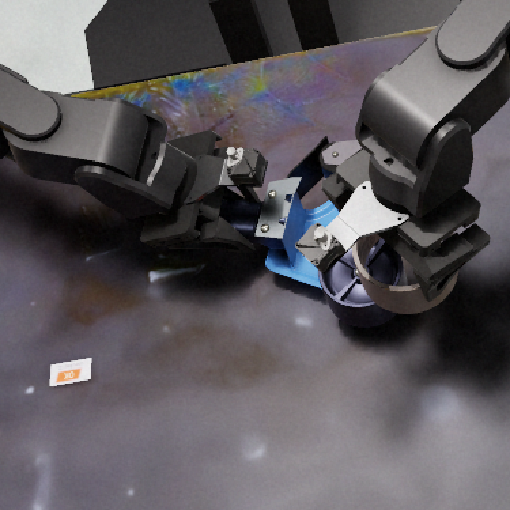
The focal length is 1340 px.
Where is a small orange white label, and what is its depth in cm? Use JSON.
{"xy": [78, 367], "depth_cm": 125.8}
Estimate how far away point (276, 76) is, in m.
1.400
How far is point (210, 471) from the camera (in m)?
1.200
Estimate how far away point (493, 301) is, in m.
1.252
